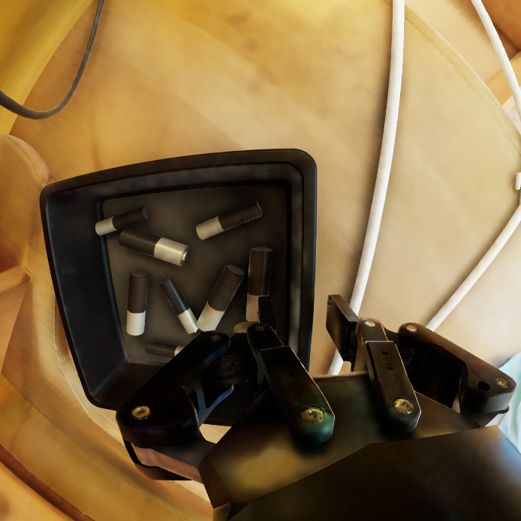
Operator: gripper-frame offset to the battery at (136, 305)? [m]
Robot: Using the gripper's own axes, the move from the fingertips to the battery at (136, 305) is 0.111 metres to the left, 0.014 metres down and 0.043 metres forward.
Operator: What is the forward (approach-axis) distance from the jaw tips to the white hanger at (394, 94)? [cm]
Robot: Something like 2.5 centimetres.
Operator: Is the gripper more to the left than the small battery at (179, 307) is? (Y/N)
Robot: N
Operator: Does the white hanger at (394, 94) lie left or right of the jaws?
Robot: Hmm, right.
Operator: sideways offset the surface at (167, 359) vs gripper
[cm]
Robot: 9.5 centimetres to the left to line up with the surface at (167, 359).
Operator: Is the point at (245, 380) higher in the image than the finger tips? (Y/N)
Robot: N.
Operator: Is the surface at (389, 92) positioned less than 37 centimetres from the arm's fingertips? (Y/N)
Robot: Y
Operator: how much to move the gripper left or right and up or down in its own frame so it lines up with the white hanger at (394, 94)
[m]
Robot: In the gripper's frame, pointing the fingers straight at the white hanger at (394, 94) calls for a shift of 0.062 metres to the right and 0.135 metres up.
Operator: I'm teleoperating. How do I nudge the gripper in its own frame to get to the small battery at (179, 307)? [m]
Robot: In the gripper's own frame, the offset from the fingertips to the small battery at (179, 307) is 0.077 metres to the left, 0.015 metres down and 0.041 metres forward.
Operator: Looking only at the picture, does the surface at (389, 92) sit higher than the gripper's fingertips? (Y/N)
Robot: Y.
